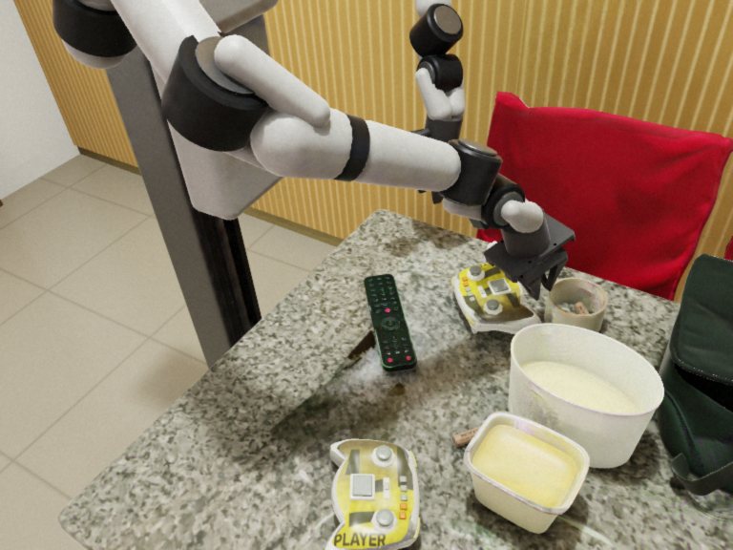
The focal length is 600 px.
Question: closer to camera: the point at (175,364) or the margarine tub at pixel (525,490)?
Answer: the margarine tub at pixel (525,490)

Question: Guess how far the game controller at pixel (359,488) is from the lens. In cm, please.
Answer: around 66.5 centimeters

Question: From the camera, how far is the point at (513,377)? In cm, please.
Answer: around 72.9 centimeters

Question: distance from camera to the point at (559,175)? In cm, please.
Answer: around 102.5 centimeters

